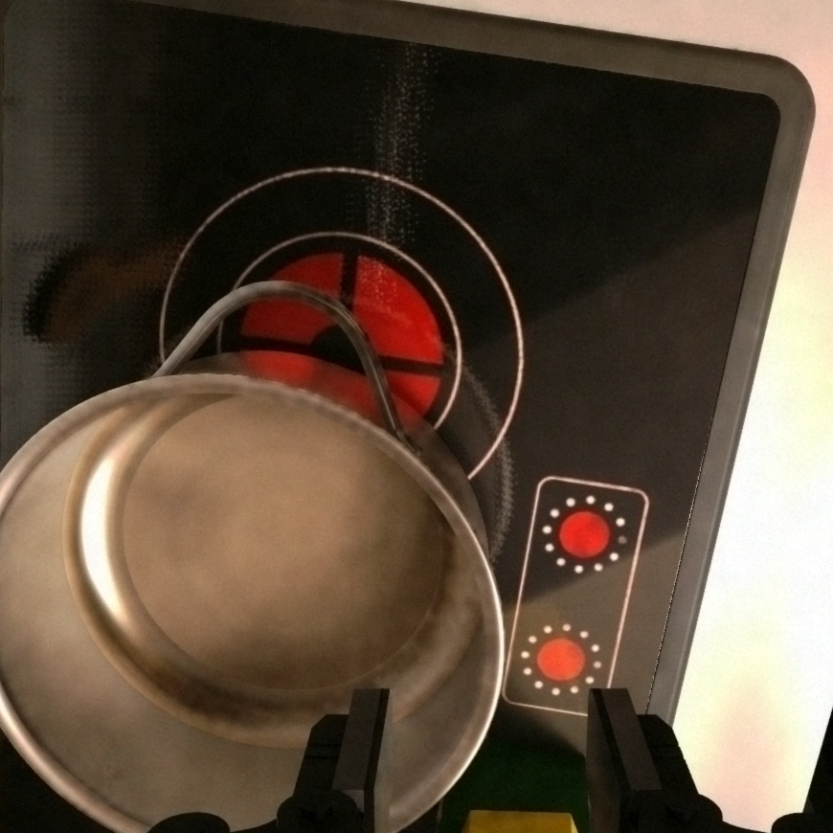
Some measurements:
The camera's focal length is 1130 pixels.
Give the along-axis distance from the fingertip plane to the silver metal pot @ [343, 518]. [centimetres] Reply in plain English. The gripper's remaining advance to be level with the silver metal pot @ [343, 518] is 9 cm.
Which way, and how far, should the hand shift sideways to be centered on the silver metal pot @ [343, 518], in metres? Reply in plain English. In the left-right direction, the silver metal pot @ [343, 518] is displaced from the claw by 0.04 m to the left.
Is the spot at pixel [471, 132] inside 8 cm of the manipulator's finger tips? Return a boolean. false
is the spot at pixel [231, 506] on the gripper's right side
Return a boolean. false
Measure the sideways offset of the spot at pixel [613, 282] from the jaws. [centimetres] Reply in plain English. With respect to the gripper tips, the lateral displacement of the spot at pixel [613, 282] is 3 cm to the right.
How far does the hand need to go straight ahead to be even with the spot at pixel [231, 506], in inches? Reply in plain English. For the fingertips to be even with the spot at pixel [231, 506], the arm must advance 4 in.
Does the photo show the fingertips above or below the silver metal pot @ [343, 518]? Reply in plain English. The fingertips appear below the silver metal pot @ [343, 518] in the photo.
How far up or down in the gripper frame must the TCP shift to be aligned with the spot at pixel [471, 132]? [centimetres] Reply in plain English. The TCP, moving up or down in the gripper's frame to center on the spot at pixel [471, 132], needs to go 11 cm up.
